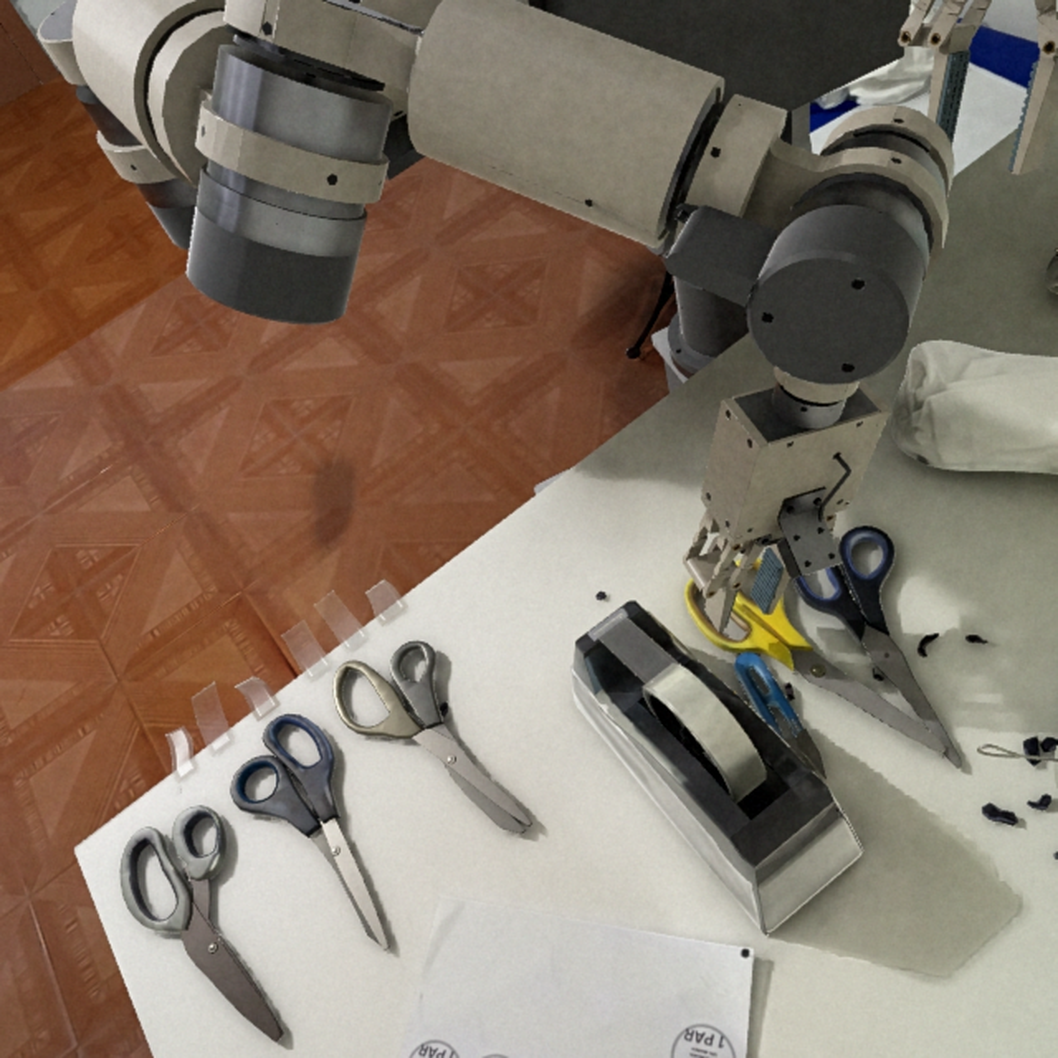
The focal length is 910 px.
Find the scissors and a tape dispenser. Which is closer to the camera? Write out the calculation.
Scissors: pixel (329, 830), depth ≈ 65.8 cm
Tape dispenser: pixel (652, 729), depth ≈ 57.3 cm
Comparison: 57.3 < 65.8
Closer: tape dispenser
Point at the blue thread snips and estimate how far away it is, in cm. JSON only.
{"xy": [786, 708], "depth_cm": 62.9}
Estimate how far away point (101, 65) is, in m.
0.495
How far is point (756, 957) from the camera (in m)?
0.553
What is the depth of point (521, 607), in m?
0.734
